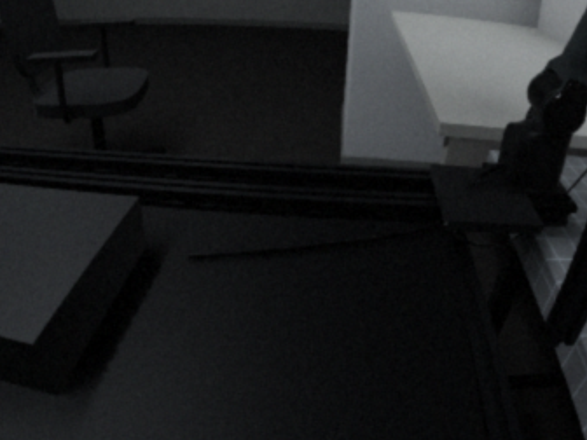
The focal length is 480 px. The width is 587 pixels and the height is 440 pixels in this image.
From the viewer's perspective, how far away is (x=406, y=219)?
0.623m

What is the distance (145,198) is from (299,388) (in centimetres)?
35.5

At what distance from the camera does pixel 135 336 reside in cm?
43.9

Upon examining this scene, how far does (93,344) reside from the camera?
1.390 feet

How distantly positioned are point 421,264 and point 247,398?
0.864 feet

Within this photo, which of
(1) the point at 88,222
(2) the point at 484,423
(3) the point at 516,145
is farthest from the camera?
(3) the point at 516,145

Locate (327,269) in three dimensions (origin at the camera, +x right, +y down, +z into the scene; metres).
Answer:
(0.038, 0.056, 0.537)

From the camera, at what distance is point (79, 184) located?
62.3 centimetres

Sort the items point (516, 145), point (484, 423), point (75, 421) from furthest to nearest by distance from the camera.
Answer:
point (516, 145) → point (484, 423) → point (75, 421)

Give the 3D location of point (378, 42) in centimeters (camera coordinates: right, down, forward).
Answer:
(36.9, -75.7, 195.3)

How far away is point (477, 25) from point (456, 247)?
1.498 metres

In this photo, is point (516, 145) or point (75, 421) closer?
point (75, 421)

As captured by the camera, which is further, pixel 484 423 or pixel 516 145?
pixel 516 145

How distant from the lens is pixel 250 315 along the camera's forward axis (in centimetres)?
47.4

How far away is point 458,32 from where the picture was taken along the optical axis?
5.170 ft

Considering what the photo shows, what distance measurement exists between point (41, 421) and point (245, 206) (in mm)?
374

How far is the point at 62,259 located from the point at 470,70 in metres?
1.094

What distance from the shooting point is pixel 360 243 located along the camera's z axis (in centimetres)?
57.9

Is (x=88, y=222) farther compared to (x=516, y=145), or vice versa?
(x=516, y=145)

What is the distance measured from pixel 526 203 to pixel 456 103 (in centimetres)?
41.8

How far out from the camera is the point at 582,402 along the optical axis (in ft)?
1.468

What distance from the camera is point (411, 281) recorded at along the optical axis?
52.1 centimetres

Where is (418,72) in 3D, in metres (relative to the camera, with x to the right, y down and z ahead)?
(0.313, -0.362, 1.130)
